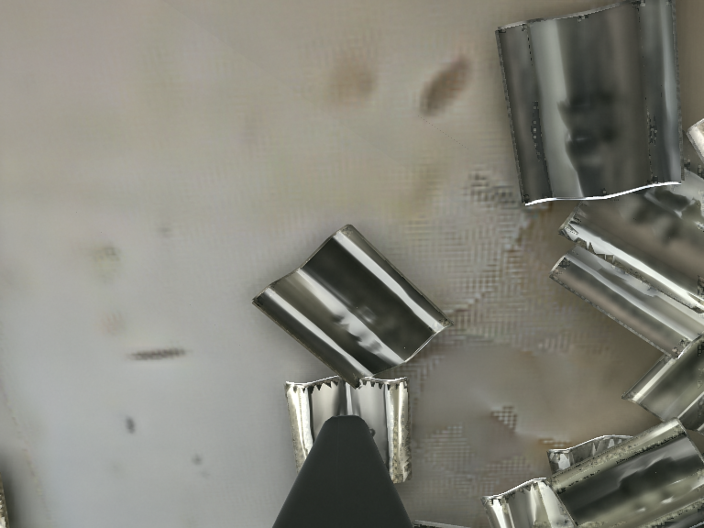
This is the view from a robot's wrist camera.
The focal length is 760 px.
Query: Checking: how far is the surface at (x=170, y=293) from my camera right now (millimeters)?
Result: The z-distance from the camera to the surface at (x=170, y=293) is 87mm.
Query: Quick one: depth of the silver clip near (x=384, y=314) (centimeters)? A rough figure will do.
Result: Seen from the camera, the silver clip near (x=384, y=314) lies at a depth of 9cm.
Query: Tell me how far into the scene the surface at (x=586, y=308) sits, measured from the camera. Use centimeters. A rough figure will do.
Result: The surface at (x=586, y=308) appears at a camera distance of 9cm.
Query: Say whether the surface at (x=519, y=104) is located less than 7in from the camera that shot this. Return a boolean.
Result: true
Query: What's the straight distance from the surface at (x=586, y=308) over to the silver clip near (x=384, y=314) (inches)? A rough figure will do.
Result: A straight line from the surface at (x=586, y=308) to the silver clip near (x=384, y=314) would be 1in long.
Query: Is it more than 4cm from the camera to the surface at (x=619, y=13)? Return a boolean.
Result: true
